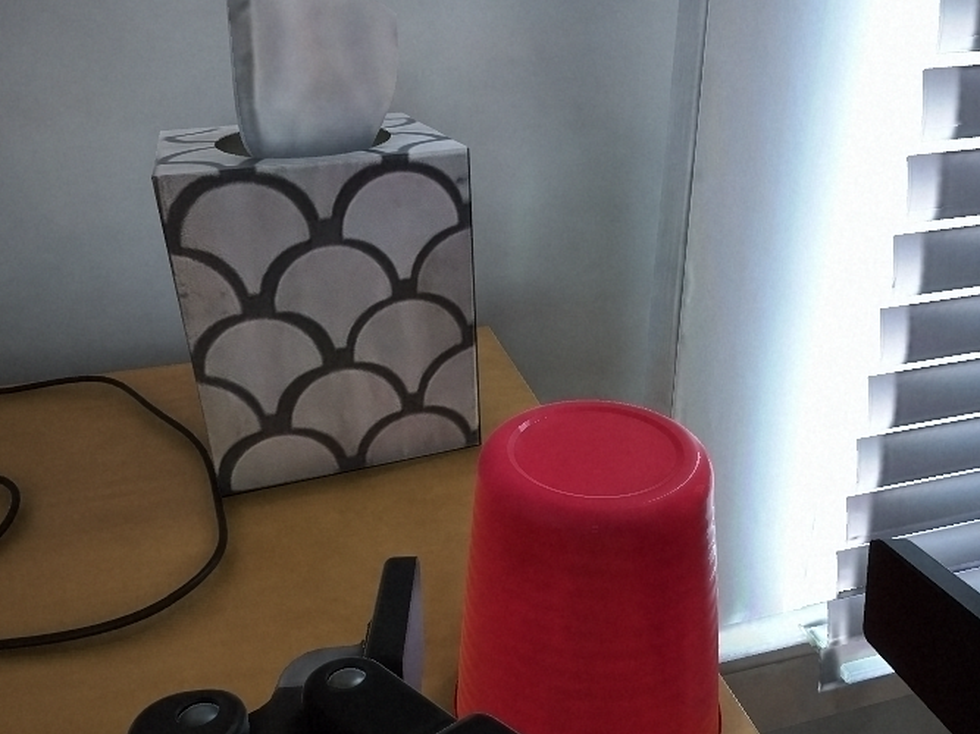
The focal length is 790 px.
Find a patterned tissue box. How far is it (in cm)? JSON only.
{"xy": [375, 295], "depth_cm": 30.6}
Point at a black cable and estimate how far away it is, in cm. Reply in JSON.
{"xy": [181, 592], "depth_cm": 26.0}
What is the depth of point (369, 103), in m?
0.287
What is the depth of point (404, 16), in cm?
43.0
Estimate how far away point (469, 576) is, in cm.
19.7
